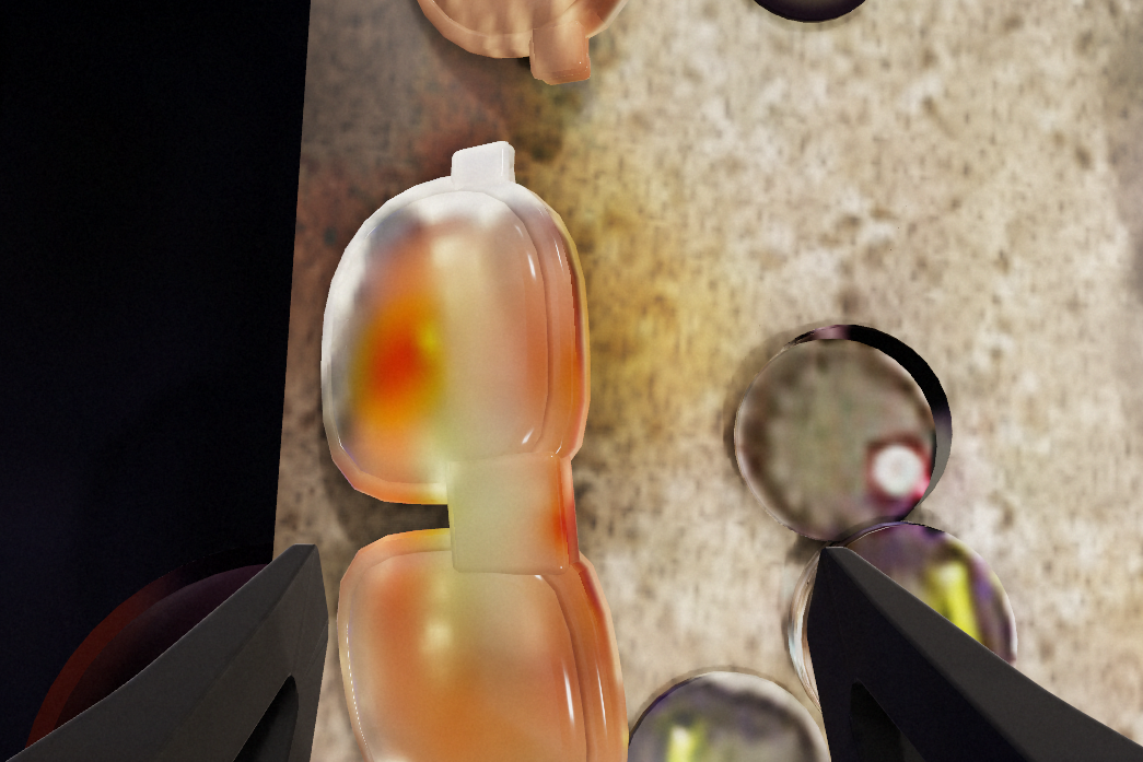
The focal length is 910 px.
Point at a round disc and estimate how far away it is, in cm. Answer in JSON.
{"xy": [828, 412], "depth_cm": 17.0}
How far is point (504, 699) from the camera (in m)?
0.144
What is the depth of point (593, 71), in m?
0.179
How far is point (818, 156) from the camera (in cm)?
18.1
